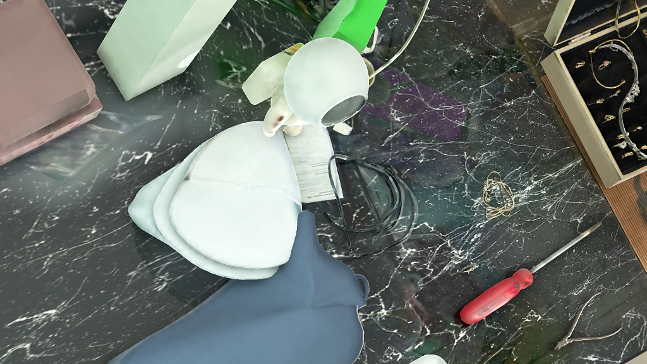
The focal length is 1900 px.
> Tell me the distance from the viewpoint to the red handled screwdriver at (522,275). A rough figure will do.
approx. 2.2 meters
> quick q: the spot at pixel (7,183) under 5.2 meters from the cam? True or false?
true
> Distance between the white cable at (378,70) and the black cable coil at (390,226) please
A rough figure will do.
approx. 0.2 meters
